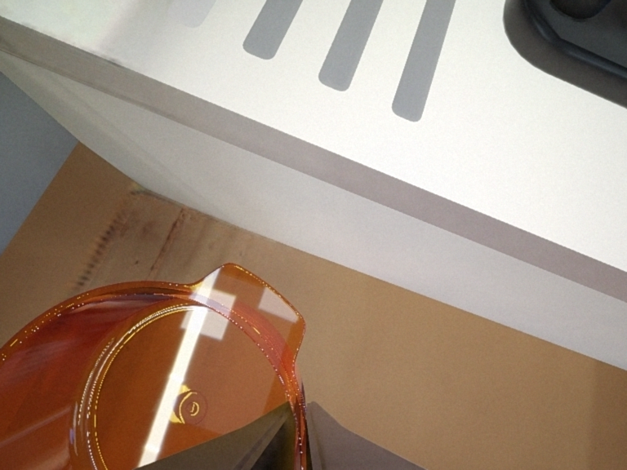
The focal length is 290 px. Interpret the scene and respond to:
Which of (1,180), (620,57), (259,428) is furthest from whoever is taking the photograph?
(1,180)

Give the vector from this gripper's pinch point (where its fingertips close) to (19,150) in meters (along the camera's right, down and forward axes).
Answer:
(-0.092, -0.080, 0.009)

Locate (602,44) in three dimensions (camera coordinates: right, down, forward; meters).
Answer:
(0.070, -0.046, 0.071)

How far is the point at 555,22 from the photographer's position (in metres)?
0.070

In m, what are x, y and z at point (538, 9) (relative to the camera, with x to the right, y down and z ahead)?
(0.054, -0.054, 0.070)

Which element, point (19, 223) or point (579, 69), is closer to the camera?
point (579, 69)

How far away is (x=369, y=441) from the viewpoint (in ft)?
0.134

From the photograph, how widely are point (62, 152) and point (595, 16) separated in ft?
0.563

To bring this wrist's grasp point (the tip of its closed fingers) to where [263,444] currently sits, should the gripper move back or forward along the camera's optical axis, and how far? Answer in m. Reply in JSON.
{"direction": "back", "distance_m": 0.044}

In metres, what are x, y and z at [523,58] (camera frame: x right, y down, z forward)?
(0.055, -0.046, 0.076)

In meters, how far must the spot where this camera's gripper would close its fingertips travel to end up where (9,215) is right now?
0.118

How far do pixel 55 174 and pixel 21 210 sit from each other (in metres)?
0.017

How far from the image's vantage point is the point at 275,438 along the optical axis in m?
0.047

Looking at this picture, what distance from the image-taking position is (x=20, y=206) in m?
0.103

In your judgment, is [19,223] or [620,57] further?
[19,223]

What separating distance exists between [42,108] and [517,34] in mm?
144

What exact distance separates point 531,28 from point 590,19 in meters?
0.016

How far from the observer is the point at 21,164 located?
9.7cm

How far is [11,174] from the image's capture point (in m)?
0.096

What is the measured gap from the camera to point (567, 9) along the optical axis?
70 millimetres

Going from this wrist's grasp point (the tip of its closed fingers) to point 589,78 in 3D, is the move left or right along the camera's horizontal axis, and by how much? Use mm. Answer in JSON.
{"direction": "right", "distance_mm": 73}

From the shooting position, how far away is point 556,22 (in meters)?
0.070

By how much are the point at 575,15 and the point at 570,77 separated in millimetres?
13

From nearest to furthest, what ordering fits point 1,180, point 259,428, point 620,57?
point 259,428
point 620,57
point 1,180

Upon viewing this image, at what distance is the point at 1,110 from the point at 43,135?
0.051 feet

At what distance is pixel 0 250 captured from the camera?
0.333 feet
